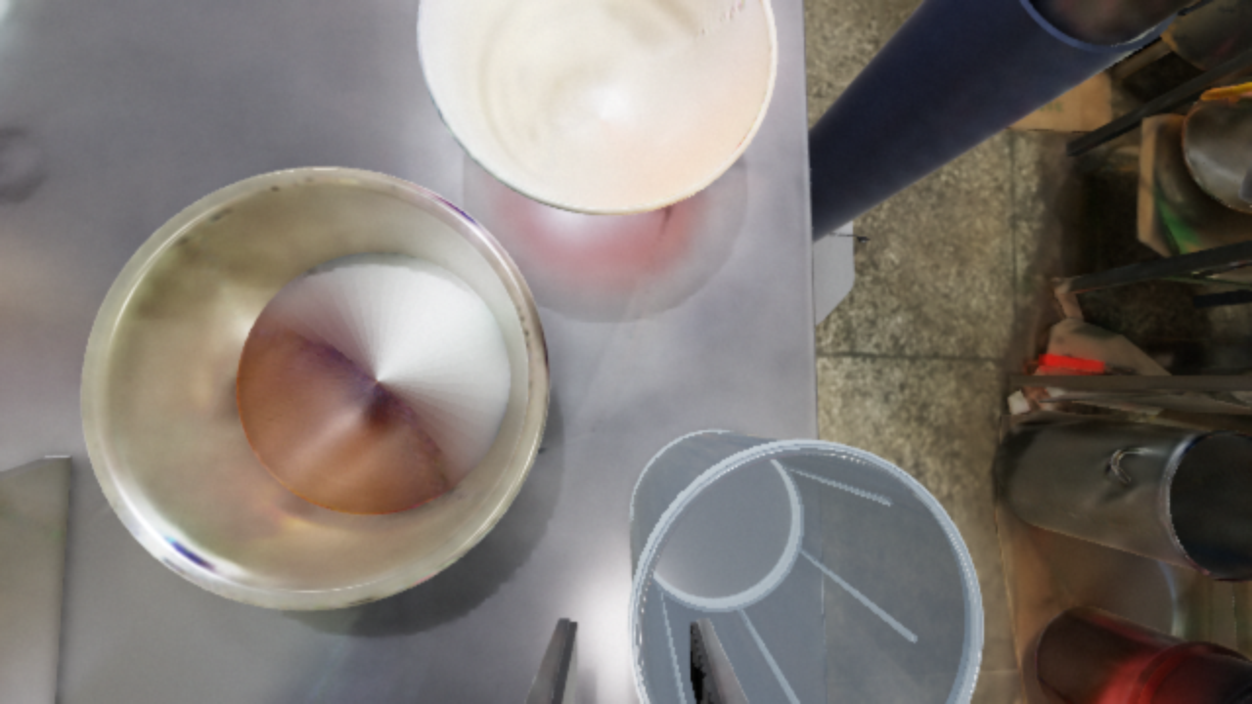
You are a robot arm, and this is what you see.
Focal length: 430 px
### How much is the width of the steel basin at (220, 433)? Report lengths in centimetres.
roughly 23.3 centimetres

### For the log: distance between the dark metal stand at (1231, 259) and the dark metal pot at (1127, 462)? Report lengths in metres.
roughly 0.464 metres

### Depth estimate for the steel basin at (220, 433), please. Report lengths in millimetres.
roughly 263 millimetres

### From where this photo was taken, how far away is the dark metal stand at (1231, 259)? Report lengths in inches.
roughly 34.9 inches

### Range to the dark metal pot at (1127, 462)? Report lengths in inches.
roughly 36.0 inches

